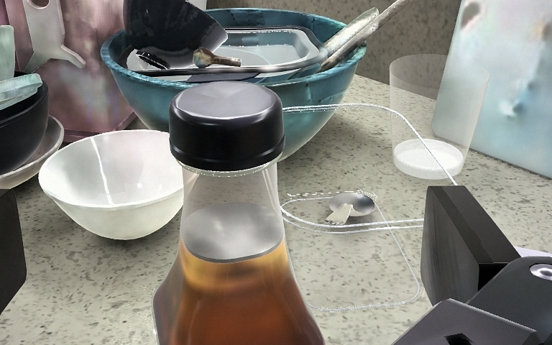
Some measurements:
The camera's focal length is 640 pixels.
| range the pale green dish located at column 14, row 90 to pixel column 138, row 252 | 183 mm |
| nearer to lens (pixel column 138, row 252 / the peeler located at column 51, row 25) | pixel column 138, row 252 |
| pixel column 23, row 172–the peeler located at column 51, row 25 distance | 159 mm |
| the pale green dish located at column 14, row 90 depth from viewpoint | 549 mm |
| pixel column 87, row 290 depth | 466 mm |
| the white bowl located at column 136, row 183 vs pixel column 315, row 5 farther | pixel column 315, row 5 |
| camera distance difference pixel column 443, row 37 vs pixel column 23, row 172 | 182 mm |
| pixel column 87, row 290 → the white bowl located at column 136, row 183 length | 126 mm |
